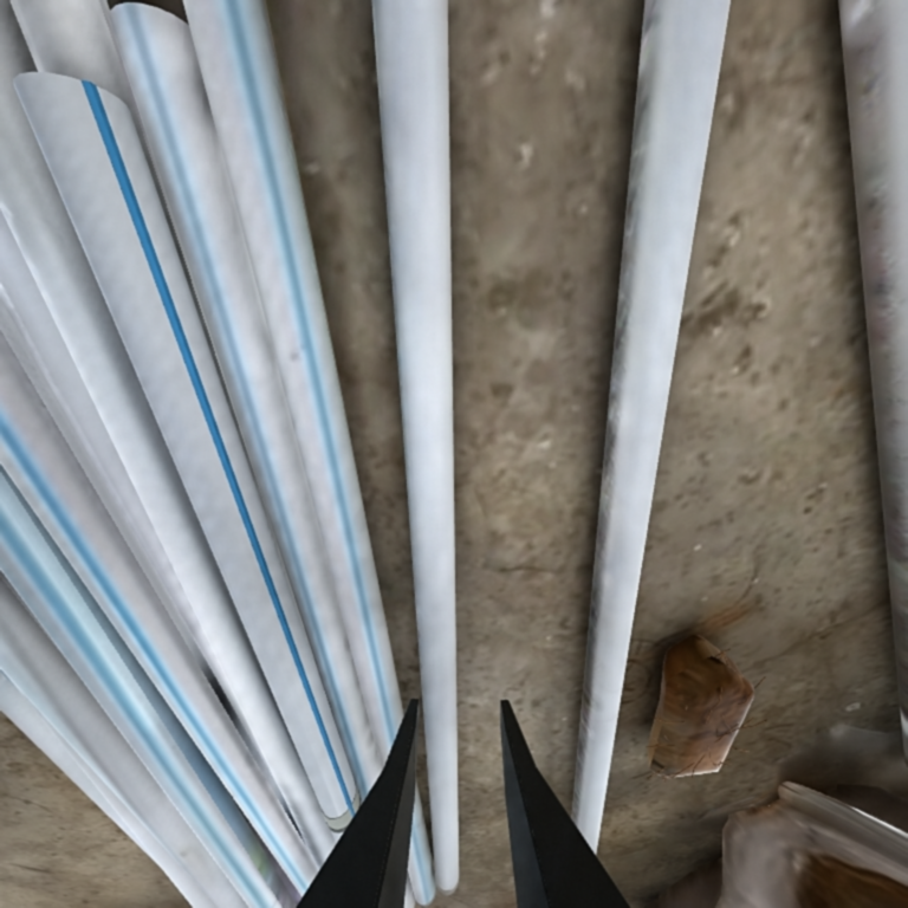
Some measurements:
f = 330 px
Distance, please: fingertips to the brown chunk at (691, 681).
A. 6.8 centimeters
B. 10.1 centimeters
B
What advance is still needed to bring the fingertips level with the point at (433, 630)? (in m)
0.010 meters.
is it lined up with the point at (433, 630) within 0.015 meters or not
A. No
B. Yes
A
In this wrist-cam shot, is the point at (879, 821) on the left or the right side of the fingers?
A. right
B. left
A
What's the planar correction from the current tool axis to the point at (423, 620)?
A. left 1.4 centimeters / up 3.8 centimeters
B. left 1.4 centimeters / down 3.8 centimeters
A
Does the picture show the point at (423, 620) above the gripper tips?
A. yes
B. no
A
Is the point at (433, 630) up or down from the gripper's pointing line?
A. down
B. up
B
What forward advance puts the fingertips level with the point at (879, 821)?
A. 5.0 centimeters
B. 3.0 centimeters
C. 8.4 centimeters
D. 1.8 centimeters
B
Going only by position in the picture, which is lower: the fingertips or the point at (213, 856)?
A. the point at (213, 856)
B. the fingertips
A
